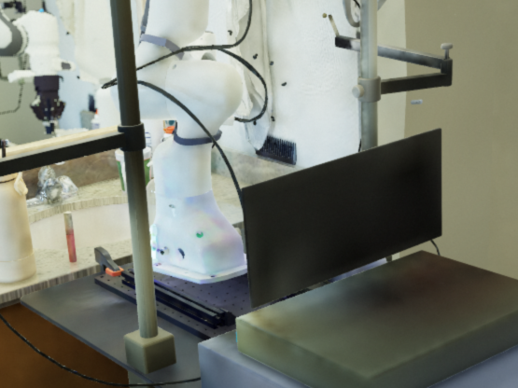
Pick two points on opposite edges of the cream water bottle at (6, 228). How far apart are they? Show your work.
Actual size ~ 20.6 cm
Edges: (0, 183), (15, 282)
Apparent size = sqrt((15 - 0)**2 + (282 - 183)**2) = 100 px
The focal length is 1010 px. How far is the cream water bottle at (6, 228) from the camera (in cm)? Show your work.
Distance from the camera = focal length * actual size / apparent size = 1010 * 20.6 / 100 = 208.1 cm
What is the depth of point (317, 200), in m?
1.506
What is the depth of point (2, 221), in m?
2.016
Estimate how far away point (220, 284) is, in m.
1.977
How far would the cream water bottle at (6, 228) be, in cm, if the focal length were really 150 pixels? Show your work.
Distance from the camera = focal length * actual size / apparent size = 150 * 20.6 / 100 = 30.9 cm
